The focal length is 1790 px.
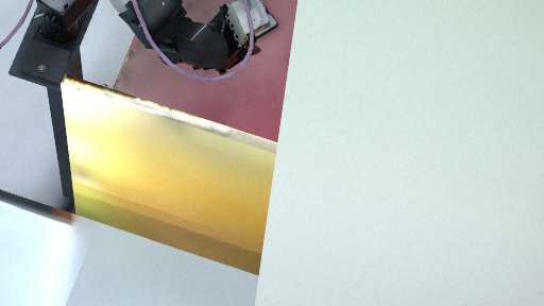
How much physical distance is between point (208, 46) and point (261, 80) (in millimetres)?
384

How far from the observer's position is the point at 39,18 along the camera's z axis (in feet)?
10.082

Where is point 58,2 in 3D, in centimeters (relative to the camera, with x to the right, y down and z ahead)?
(-35.6, -25.1, 300.1)

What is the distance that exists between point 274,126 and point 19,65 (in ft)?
1.509

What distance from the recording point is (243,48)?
114.03 inches

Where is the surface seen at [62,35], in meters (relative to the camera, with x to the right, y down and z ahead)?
(-0.366, -0.205, 3.132)

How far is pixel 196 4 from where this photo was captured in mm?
3220

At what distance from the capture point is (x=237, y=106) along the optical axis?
3.147 metres

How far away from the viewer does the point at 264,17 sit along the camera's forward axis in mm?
2853

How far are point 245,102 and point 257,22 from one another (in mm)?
329

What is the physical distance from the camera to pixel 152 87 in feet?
10.345

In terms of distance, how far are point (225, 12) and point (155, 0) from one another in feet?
0.469

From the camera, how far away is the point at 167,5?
2.824 metres

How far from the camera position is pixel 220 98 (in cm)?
315.2

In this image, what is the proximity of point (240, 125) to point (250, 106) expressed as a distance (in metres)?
0.040

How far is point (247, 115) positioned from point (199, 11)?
22.0cm

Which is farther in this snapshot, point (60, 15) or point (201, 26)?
point (60, 15)

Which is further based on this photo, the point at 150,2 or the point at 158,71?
the point at 158,71

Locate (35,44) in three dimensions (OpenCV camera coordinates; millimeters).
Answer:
(-415, -191, 3151)

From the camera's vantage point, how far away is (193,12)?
321.4 cm

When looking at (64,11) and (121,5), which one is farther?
(64,11)
